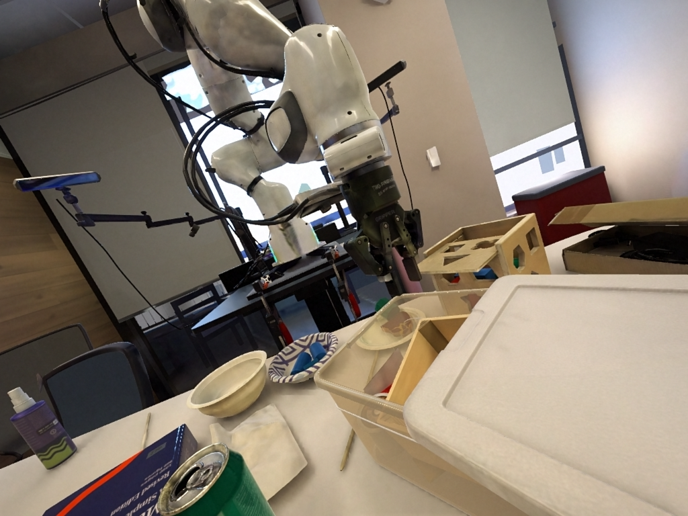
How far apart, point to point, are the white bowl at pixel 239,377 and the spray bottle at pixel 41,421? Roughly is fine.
43 cm.
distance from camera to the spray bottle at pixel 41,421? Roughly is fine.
56 cm.
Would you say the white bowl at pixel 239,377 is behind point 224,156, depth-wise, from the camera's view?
Nope.
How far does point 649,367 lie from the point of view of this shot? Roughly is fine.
15 cm.
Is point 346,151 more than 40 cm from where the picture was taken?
Nope.
